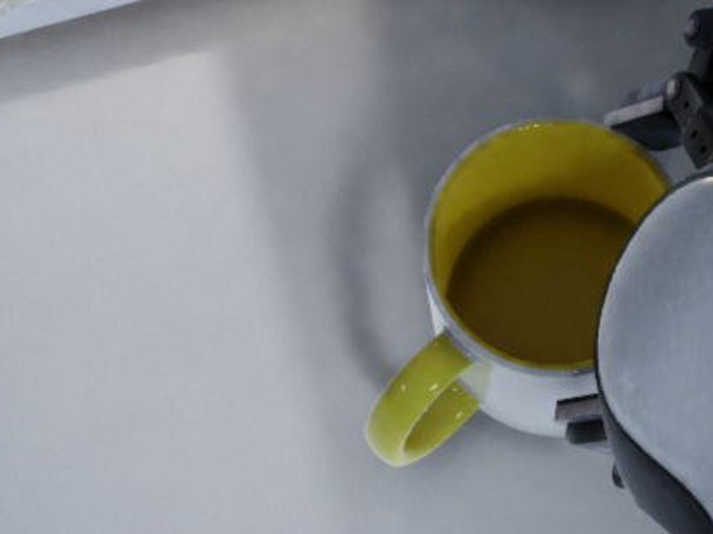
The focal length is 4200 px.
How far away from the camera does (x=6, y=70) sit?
1.402 metres

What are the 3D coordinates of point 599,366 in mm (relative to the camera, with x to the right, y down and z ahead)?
(58, 24, 999)

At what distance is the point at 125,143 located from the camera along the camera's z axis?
4.574 feet

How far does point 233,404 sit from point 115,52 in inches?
5.00

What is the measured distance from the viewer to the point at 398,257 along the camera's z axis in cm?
138.0

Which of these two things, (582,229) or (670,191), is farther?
(582,229)

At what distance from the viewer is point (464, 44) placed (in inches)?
54.94

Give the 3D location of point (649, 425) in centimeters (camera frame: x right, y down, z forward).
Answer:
(6.8, 3.7, 97.3)

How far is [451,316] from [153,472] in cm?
14.2

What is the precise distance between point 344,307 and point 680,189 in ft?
1.289

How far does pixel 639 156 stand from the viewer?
50.58 inches

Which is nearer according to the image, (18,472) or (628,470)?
(628,470)

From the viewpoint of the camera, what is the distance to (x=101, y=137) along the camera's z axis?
1.395 m

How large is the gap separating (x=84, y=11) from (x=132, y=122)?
0.041 metres

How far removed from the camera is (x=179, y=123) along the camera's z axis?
1.395 m

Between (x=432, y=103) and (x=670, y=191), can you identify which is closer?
(x=670, y=191)

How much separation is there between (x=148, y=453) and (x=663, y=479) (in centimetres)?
42.3

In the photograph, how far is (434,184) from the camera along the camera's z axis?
4.543ft

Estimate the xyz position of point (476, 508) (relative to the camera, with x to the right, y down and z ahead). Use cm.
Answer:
(3.9, 7.8, 135.8)

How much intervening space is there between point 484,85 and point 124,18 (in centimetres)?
12.3

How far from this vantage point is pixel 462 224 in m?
1.342
